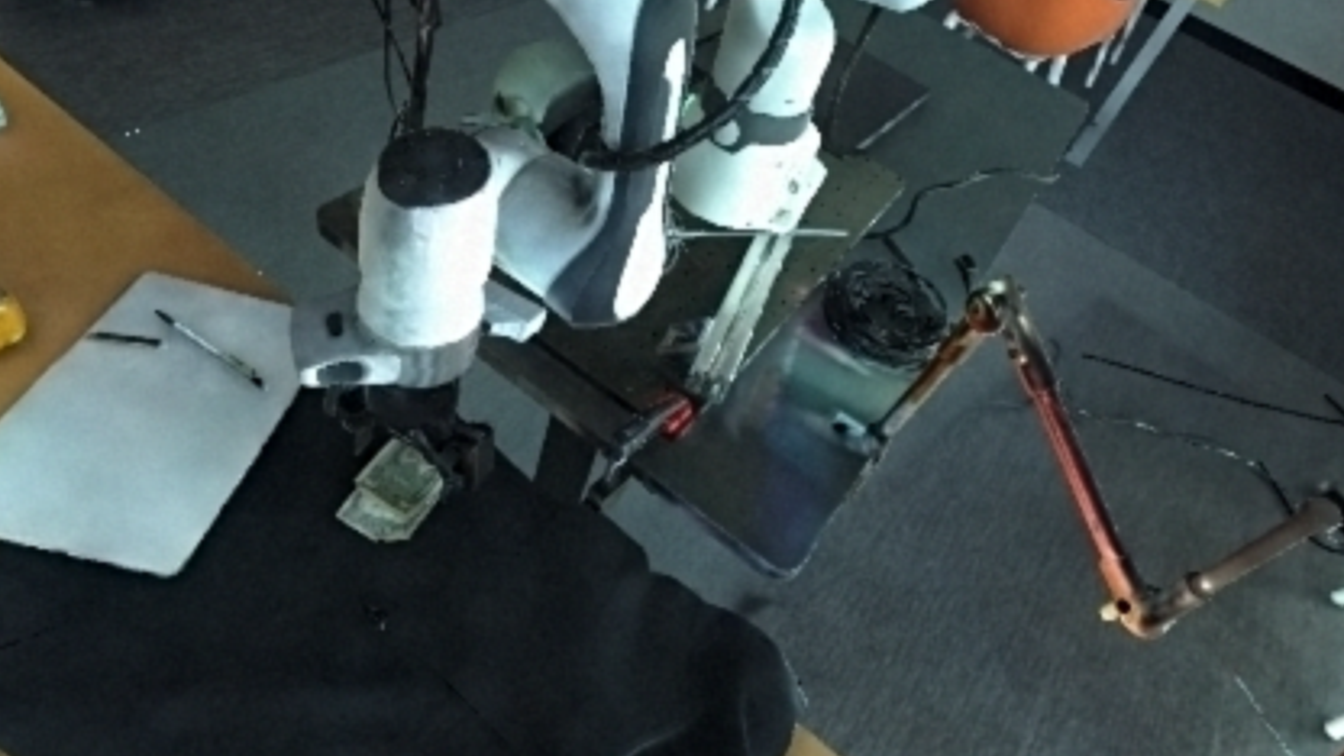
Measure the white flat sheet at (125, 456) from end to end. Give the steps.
True span ≈ 29.9 cm
Endpoints: (38, 548), (274, 300)
Span in the image = sqrt((274 - 38)^2 + (548 - 300)^2) = 342 px
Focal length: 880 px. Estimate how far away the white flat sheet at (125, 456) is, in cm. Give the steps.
Depth = focal length * true span / span in the image = 880 * 29.9 / 342 = 76.9 cm
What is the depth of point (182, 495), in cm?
73.0
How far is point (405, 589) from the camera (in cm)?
73.9
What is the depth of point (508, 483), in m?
0.819
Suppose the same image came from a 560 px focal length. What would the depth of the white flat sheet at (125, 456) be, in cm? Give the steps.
Depth = focal length * true span / span in the image = 560 * 29.9 / 342 = 49.0 cm
